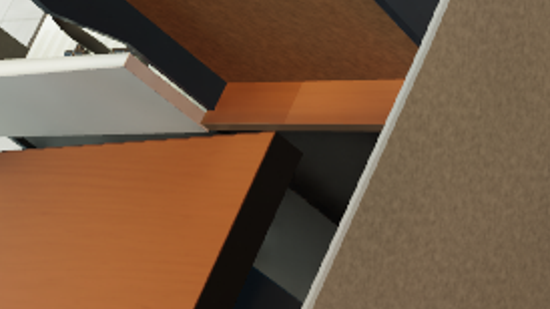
depth of point x=352, y=249: 1.23 m
point x=548, y=183 distance from lens: 1.35 m
point x=324, y=249 distance to camera: 1.95 m
